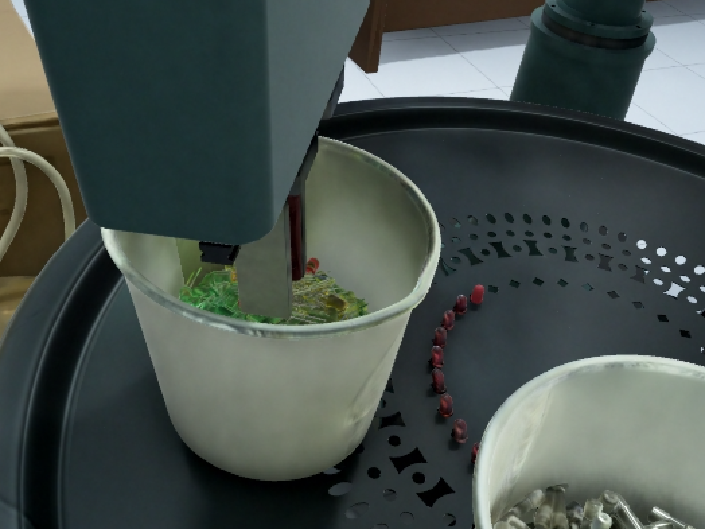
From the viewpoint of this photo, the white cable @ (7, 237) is 49.1 cm away.
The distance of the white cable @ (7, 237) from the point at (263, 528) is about 34.0 cm.
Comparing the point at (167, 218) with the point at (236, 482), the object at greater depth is the point at (236, 482).
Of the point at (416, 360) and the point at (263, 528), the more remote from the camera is the point at (416, 360).
